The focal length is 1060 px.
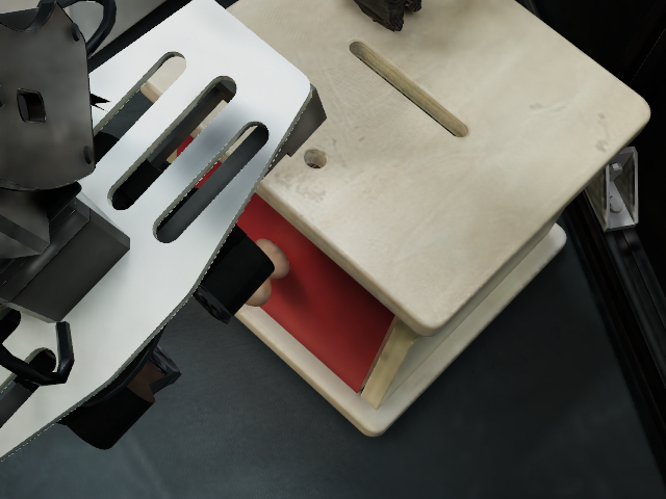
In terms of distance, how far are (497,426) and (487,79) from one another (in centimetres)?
15.3

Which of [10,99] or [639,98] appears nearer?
[10,99]

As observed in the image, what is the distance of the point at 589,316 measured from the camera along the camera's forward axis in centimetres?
50.8

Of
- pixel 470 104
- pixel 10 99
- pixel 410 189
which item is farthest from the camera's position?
pixel 470 104

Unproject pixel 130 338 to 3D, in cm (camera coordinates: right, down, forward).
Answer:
(-4.9, 2.2, 25.9)

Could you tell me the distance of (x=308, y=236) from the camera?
38.2cm

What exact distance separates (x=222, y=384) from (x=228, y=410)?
0.040 ft

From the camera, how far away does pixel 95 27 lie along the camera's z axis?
0.511 meters

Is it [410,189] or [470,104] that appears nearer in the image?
[410,189]

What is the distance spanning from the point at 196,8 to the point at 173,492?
22.3cm

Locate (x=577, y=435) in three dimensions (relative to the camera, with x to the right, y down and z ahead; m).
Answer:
(0.109, 0.083, 0.475)

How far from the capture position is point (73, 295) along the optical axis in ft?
0.844

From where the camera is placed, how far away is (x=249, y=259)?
302 millimetres

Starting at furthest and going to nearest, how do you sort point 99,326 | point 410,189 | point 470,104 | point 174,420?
point 174,420 → point 470,104 → point 410,189 → point 99,326

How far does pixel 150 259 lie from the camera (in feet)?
0.864

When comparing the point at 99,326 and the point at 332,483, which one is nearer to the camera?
the point at 99,326

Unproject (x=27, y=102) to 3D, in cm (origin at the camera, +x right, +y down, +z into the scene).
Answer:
(-5.4, -2.6, 18.7)

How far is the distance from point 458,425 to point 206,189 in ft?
0.738

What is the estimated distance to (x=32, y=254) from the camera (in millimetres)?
218

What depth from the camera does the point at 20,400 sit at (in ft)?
0.903

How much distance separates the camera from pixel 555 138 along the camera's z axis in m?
0.416

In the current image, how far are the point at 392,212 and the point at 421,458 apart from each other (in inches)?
4.97

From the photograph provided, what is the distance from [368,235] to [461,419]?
5.06 inches
